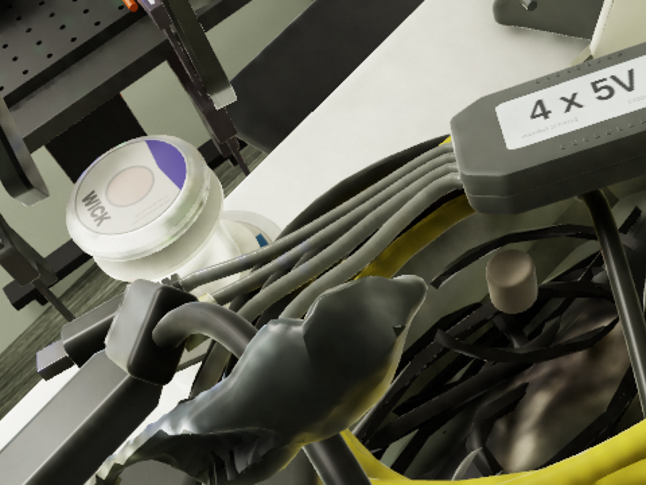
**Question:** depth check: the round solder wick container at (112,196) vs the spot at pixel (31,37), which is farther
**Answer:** spot at pixel (31,37)

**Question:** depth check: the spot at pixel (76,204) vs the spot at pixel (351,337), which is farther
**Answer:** spot at pixel (76,204)

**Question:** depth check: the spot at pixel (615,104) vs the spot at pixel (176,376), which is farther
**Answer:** spot at pixel (176,376)

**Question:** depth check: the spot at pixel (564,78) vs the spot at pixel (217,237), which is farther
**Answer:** spot at pixel (217,237)

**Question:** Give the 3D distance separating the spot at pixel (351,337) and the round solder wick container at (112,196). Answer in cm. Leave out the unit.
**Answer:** 21.1

